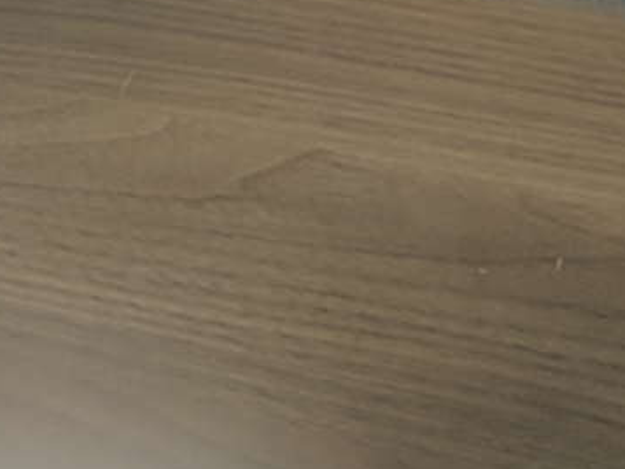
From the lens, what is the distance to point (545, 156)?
0.767 feet

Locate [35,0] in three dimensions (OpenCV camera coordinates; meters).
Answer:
(-0.089, -0.075, 0.259)

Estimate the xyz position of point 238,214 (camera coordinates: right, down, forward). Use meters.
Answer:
(-0.021, -0.006, 0.235)

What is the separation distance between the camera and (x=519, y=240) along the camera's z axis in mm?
227

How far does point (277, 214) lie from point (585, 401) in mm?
102

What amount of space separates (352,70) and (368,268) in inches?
2.51

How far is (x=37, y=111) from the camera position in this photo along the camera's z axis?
248mm

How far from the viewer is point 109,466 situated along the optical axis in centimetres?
21.8

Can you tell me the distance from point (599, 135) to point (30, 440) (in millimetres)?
185

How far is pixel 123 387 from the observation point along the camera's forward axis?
22.3 cm

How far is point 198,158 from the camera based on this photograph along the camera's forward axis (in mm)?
240

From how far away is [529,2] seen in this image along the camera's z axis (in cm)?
24.8

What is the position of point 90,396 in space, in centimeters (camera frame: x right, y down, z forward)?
(-6.1, 4.4, 22.3)

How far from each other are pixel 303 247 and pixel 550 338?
2.96 inches

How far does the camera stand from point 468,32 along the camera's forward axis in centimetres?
24.7

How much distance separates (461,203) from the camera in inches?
9.11
